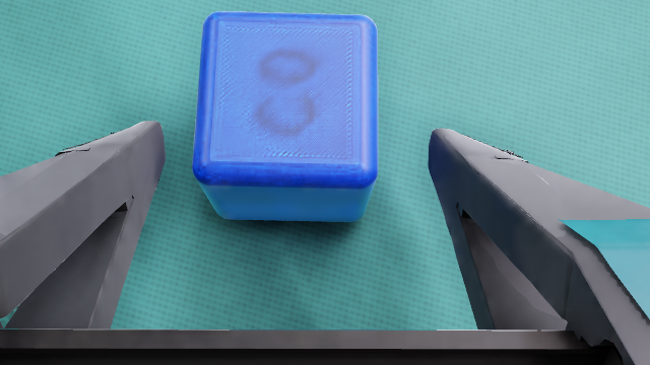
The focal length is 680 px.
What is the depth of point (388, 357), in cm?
9.1
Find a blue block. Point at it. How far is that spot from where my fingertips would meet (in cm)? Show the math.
Where the fingertips would meet: pixel (297, 132), depth ≈ 16.3 cm
Blue block: pixel (271, 85), depth ≈ 14.6 cm
Forward = object depth - fingertip depth = 14.6 - 16.3 = -1.7 cm
Right of the fingertips ≈ -0.5 cm
Down from the fingertips ≈ -0.9 cm
Total distance = √(forward² + right² + down²) = √((-1.7)² + (-0.5)² + (-0.9)²) = 2.0 cm
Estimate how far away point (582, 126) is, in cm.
18.8
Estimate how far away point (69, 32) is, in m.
0.19
